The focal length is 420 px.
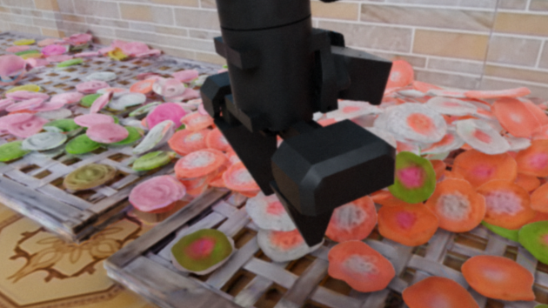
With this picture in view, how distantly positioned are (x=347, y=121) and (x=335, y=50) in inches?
2.49

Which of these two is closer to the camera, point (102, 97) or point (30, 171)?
point (30, 171)

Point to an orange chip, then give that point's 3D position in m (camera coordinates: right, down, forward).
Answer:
[514, 277], at (0.224, 0.114, 0.391)

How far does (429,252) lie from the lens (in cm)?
43.3

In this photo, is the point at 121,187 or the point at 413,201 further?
the point at 121,187

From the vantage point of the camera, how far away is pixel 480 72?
0.74 m

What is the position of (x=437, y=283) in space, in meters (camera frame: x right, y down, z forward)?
(0.150, 0.119, 0.387)

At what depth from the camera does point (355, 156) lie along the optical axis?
0.717 ft

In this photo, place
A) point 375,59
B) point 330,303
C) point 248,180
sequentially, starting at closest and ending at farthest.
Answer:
point 375,59, point 330,303, point 248,180

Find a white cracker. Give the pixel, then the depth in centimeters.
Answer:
(417,126), 51.5 centimeters

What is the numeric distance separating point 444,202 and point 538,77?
1.235 ft

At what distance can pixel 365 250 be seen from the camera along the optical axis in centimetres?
42.7

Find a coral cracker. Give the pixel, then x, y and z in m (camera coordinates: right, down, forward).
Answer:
[522, 121], at (0.318, -0.042, 0.539)

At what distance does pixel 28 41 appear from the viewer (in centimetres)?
130.2

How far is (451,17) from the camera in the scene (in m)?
0.73

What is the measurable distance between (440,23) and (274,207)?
488mm

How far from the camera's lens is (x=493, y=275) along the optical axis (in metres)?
0.39

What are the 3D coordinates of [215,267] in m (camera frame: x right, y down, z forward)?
(-0.057, 0.111, 0.411)

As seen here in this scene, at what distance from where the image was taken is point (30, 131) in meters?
0.69

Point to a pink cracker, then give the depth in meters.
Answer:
[73,38], 1.195 meters

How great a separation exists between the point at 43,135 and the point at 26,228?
21.7 centimetres
